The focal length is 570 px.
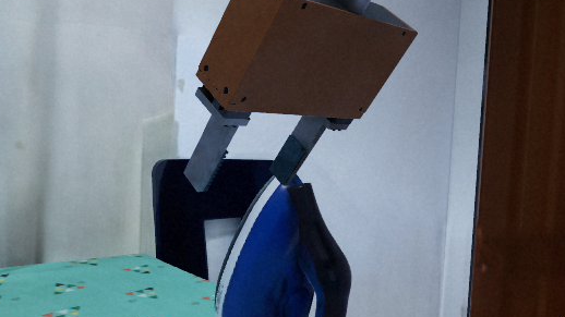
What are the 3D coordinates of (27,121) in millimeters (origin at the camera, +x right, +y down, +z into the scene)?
(-521, -76, 1155)

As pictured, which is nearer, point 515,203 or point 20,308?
point 20,308

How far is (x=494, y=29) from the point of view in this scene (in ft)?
6.785

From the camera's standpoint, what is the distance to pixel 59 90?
1171mm

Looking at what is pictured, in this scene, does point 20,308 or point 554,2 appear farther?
point 554,2

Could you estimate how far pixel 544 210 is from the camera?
1.927m

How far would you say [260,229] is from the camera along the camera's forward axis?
589 mm

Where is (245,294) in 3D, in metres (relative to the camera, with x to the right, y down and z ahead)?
(-0.038, 0.140, 0.586)

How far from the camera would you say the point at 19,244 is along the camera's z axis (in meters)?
1.157

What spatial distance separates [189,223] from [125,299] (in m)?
0.441

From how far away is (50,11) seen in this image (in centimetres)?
116.3

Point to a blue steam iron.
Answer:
[303,257]

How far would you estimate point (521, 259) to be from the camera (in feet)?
6.518

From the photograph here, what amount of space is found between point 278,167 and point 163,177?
33.43 inches

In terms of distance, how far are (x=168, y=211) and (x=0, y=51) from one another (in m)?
0.495

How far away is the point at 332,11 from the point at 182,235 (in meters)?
1.056

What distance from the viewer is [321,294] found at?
569 millimetres
